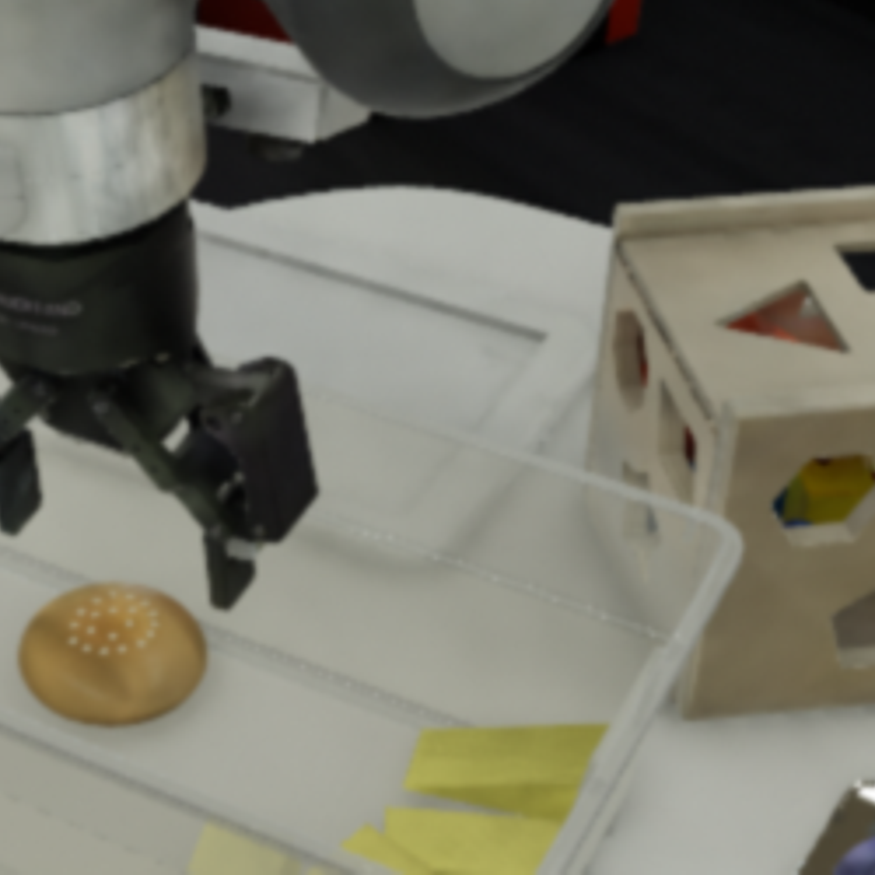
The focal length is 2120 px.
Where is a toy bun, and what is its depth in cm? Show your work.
Location: (96, 670)
Endpoints: (17, 654), (205, 654)
Span in pixels = 205 − 17 = 188 px
Physical span ≈ 7.1 cm
Distance from the camera = focal length × physical span / span in pixels = 2120 × 7.1 / 188 = 80.1 cm
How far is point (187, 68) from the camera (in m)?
0.63
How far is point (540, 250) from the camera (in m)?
1.06
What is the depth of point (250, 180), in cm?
262.5
